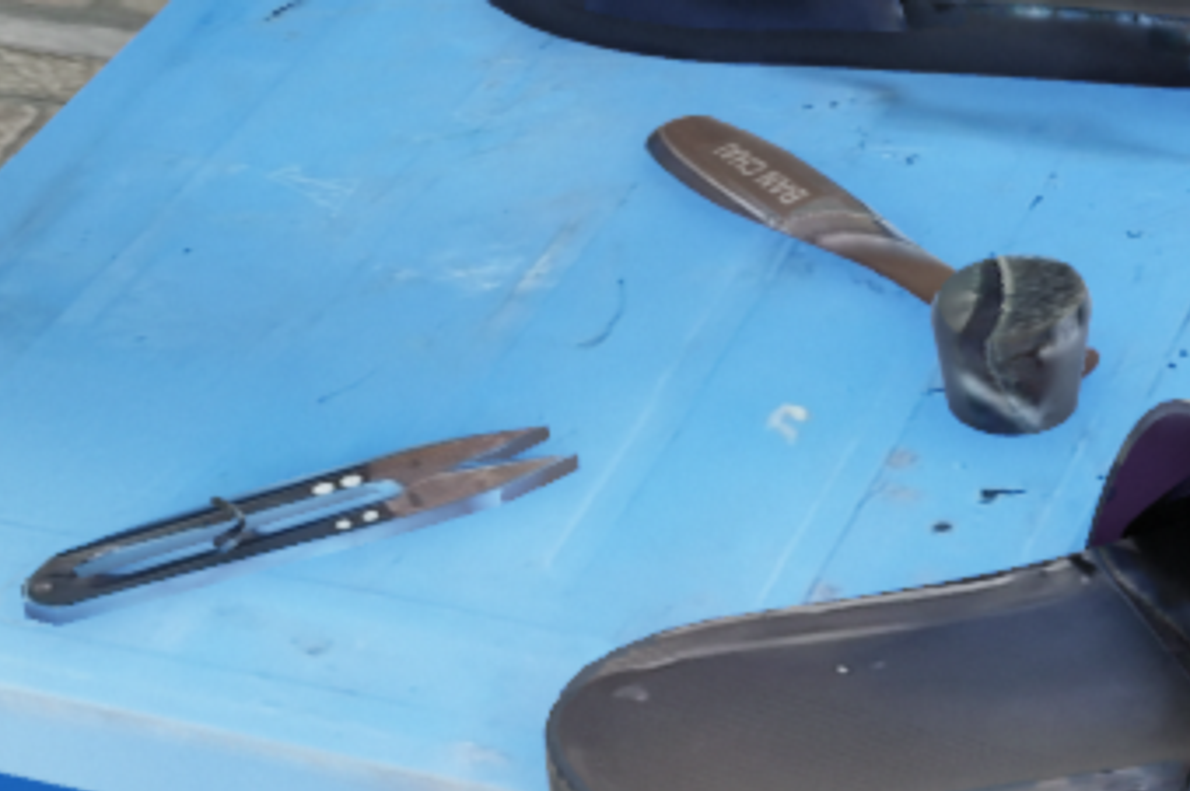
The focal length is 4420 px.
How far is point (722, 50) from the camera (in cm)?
127.7
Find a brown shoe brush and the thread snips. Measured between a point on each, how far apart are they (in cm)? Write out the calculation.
Brown shoe brush: pixel (999, 383), depth ≈ 112.2 cm
Thread snips: pixel (344, 498), depth ≈ 111.6 cm
Difference in the image plane ≈ 16.8 cm
Depth difference = 112.2 − 111.6 = 0.6 cm
Total distance = √(difference in the image plane² + depth difference²) = √(16.8² + 0.6²) = 16.8 cm
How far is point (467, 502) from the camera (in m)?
1.11
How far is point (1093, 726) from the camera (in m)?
1.01
